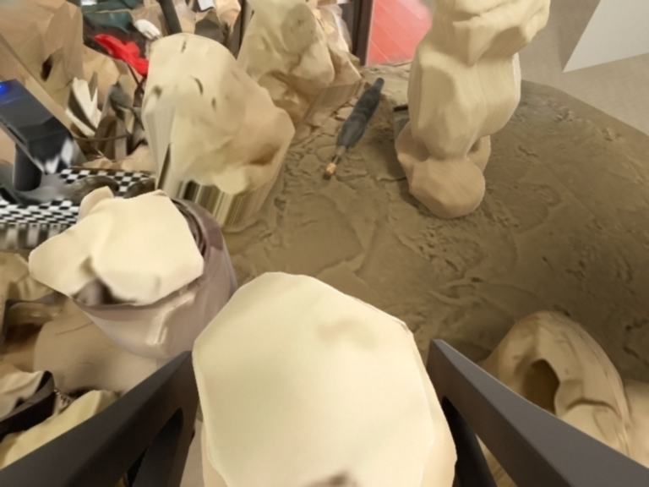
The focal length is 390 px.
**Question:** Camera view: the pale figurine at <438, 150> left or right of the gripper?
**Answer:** Easy: right.

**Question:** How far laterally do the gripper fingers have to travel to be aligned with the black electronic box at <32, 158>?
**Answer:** Close to 19.3 cm left.

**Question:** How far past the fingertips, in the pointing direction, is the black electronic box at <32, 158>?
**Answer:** Still 18.3 cm.

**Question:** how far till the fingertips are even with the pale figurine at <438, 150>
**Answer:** About 21.5 cm along the axis.

